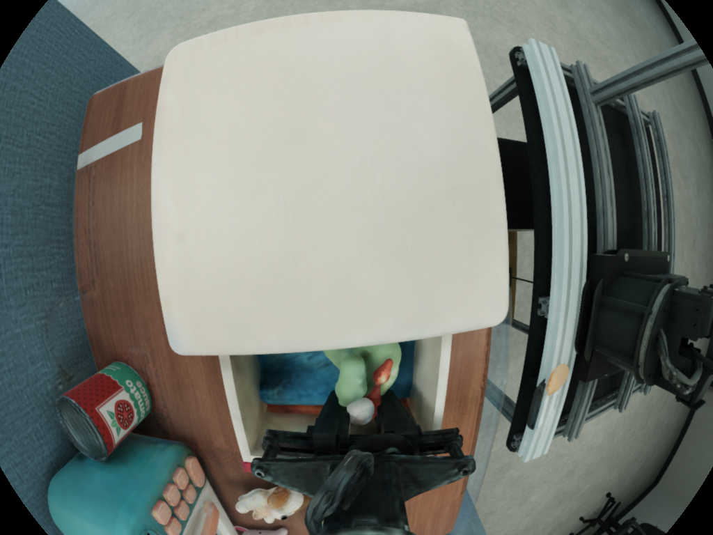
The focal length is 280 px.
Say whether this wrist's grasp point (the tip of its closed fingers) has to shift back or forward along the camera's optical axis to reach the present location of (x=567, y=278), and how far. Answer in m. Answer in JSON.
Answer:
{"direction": "forward", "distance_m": 0.055}

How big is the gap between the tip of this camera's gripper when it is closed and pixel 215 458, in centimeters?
18.4

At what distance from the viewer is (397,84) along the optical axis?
0.096m

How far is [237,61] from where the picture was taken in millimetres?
89

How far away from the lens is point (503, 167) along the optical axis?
407 mm

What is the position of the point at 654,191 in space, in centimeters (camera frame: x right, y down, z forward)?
(42.0, -10.7, 22.5)

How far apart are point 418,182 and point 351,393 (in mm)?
98

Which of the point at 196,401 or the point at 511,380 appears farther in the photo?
the point at 511,380

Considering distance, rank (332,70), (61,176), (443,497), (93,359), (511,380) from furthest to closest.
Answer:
(511,380) → (443,497) → (93,359) → (61,176) → (332,70)

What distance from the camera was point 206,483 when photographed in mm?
198

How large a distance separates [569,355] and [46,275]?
519 mm

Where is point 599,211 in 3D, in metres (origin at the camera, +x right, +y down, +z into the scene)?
(0.275, -0.063, 0.231)

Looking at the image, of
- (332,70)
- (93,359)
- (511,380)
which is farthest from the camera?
(511,380)

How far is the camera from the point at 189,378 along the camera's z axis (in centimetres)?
20.1

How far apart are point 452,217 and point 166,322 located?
12.4 cm

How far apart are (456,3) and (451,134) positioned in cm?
137.2

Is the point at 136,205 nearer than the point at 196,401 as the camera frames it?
Yes

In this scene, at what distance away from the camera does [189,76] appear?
3.45 inches

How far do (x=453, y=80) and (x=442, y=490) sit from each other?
14.29 inches

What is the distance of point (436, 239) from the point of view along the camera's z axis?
0.104 metres

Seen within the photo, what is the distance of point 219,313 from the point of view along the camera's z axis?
0.099 m

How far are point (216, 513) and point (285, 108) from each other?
33.3 centimetres

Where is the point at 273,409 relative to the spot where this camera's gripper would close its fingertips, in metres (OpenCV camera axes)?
(-0.060, 0.012, 0.005)

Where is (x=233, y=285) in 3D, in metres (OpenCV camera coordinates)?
(-0.046, 0.007, 0.099)

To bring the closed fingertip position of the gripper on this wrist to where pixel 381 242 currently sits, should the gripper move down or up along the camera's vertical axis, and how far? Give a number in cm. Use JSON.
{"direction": "up", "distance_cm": 9.3}

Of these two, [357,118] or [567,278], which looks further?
[567,278]

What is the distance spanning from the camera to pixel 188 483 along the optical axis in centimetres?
17.0
